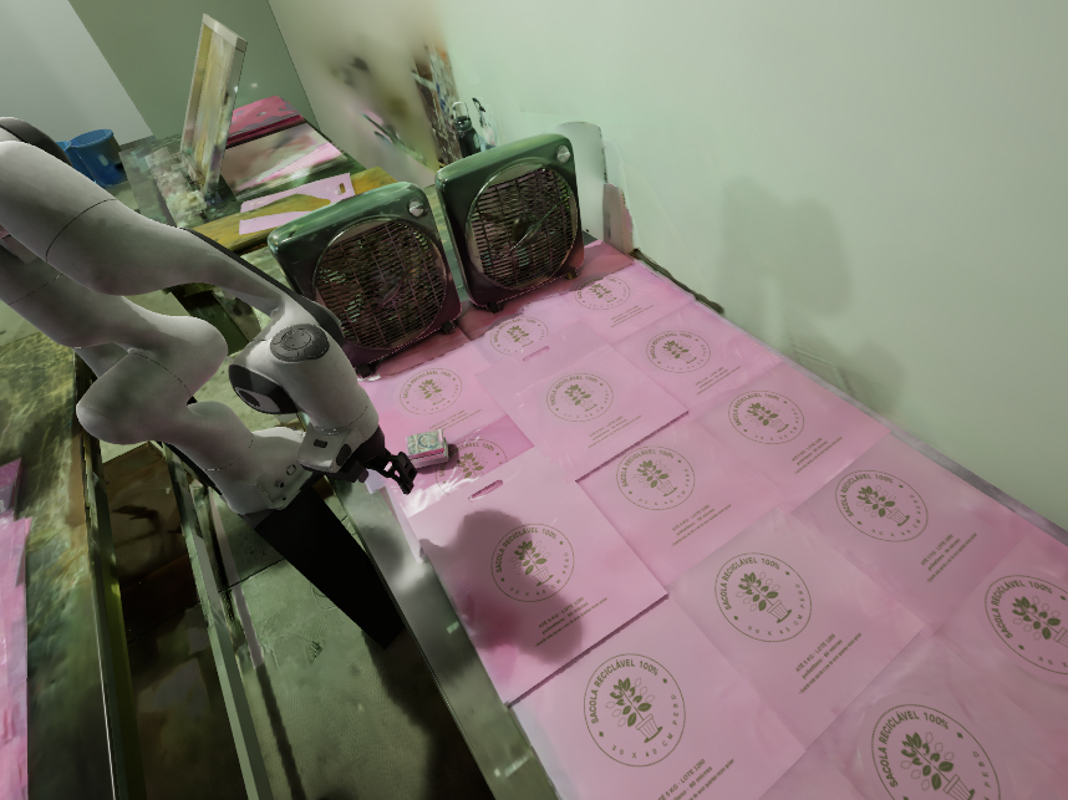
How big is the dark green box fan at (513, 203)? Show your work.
Physical size ≈ 35.9 cm
Edge pixels: (497, 146), (538, 285)
Apparent size = √((538 − 497)² + (285 − 146)²) = 145 px
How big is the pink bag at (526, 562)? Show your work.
Physical size ≈ 32.0 cm
Edge pixels: (455, 612), (599, 512)
Apparent size = √((599 − 455)² + (612 − 512)²) = 175 px
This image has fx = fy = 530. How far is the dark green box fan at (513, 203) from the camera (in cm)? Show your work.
Distance from the camera = focal length × physical size ÷ apparent size = 530 × 35.9 ÷ 145 = 131.2 cm
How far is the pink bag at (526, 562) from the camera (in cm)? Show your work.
Distance from the camera = focal length × physical size ÷ apparent size = 530 × 32.0 ÷ 175 = 96.9 cm
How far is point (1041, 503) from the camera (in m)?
0.933
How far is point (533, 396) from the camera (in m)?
1.237
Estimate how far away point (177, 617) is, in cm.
184.2
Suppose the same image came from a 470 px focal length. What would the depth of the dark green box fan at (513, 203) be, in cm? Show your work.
Distance from the camera = focal length × physical size ÷ apparent size = 470 × 35.9 ÷ 145 = 116.4 cm
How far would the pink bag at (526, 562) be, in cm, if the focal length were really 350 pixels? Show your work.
Distance from the camera = focal length × physical size ÷ apparent size = 350 × 32.0 ÷ 175 = 64.0 cm
